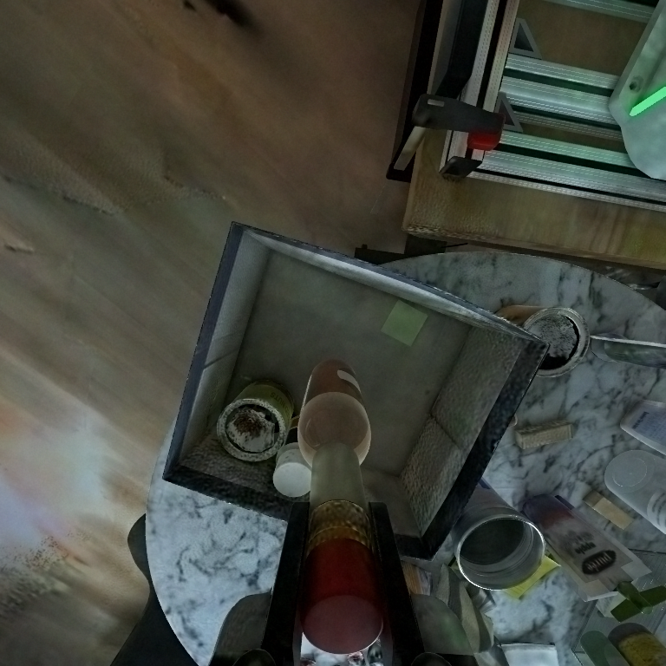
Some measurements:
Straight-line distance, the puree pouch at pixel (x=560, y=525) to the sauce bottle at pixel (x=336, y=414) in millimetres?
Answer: 454 millimetres
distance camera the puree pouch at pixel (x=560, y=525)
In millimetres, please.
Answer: 327 millimetres
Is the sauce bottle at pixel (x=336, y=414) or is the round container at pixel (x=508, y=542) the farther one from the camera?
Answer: the round container
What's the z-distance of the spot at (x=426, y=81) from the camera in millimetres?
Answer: 688 millimetres
